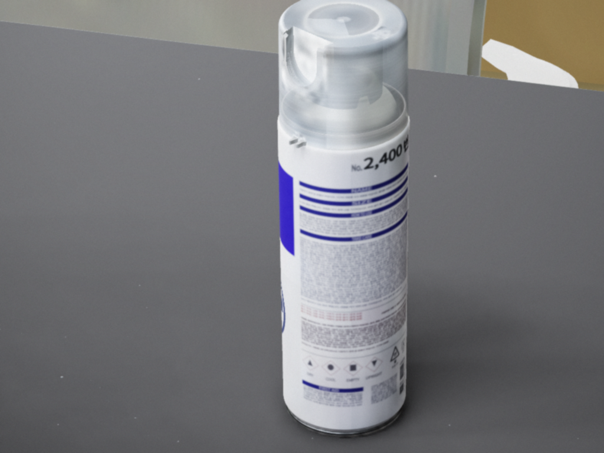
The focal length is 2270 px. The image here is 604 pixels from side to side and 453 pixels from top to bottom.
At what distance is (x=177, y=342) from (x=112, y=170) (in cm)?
18.2

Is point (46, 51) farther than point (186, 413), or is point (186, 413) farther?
point (46, 51)

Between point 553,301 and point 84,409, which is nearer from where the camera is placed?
point 84,409

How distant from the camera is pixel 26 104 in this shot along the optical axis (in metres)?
1.384

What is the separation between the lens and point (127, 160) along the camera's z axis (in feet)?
4.347

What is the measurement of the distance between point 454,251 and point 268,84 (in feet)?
0.722

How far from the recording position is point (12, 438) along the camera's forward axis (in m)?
1.099

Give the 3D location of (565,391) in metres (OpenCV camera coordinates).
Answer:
(0.131, 0.082, 1.126)

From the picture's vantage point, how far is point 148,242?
124.8cm

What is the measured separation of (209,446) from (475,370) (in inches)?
5.73

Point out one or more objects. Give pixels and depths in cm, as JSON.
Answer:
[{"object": "translucent white lid", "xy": [338, 109], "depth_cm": 100.0}, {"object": "aerosol can", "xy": [345, 204], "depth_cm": 102.5}]

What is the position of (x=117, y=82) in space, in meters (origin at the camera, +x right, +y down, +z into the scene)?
(-0.114, -0.089, 1.407)

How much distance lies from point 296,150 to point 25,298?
0.244 m

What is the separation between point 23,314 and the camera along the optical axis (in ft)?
3.904

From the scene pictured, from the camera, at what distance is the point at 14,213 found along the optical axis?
1.276 metres

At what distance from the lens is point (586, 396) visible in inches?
44.18

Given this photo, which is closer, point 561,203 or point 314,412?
point 314,412

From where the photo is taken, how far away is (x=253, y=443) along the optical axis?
43.05 inches
